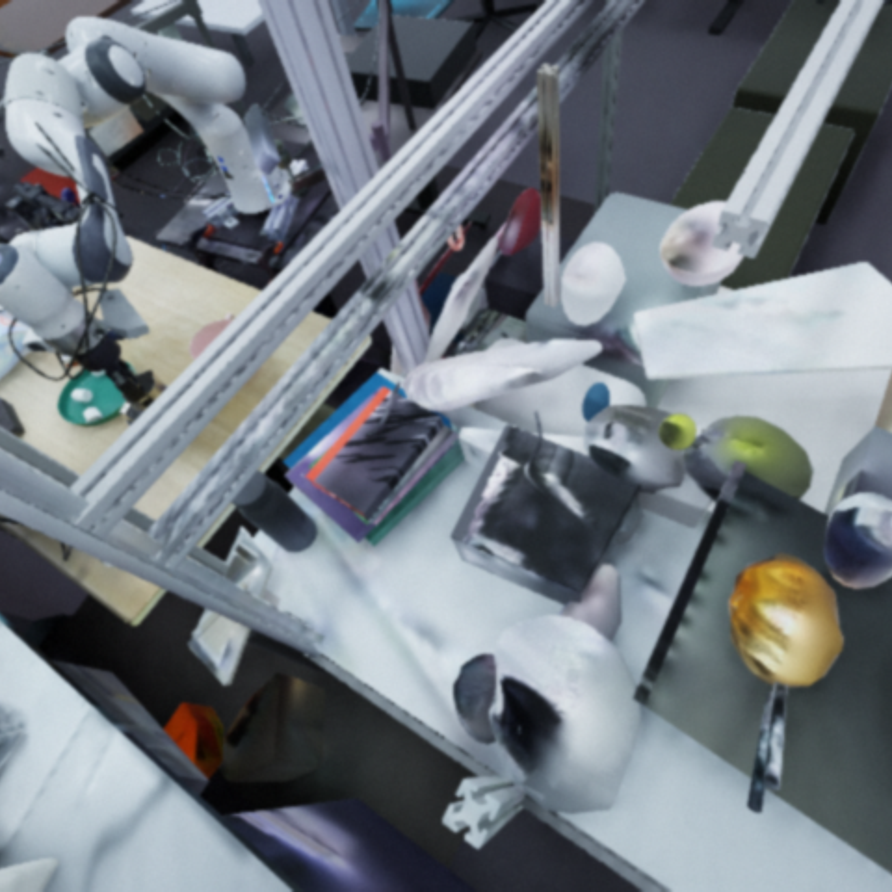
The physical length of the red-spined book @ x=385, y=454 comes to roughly 9.0 inches.
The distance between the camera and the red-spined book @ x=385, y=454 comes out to 39.6 inches.
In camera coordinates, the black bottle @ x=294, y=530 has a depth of 41.1 inches.
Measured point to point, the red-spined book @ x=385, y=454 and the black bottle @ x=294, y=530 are 9.0 inches apart.
